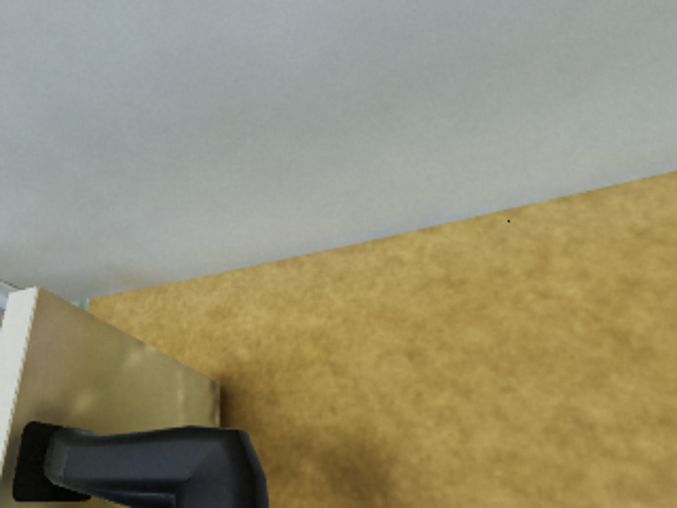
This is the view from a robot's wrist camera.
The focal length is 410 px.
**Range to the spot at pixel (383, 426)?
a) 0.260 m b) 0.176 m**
a

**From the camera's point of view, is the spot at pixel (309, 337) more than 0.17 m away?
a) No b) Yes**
b

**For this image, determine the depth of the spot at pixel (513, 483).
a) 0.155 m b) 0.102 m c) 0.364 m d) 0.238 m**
d

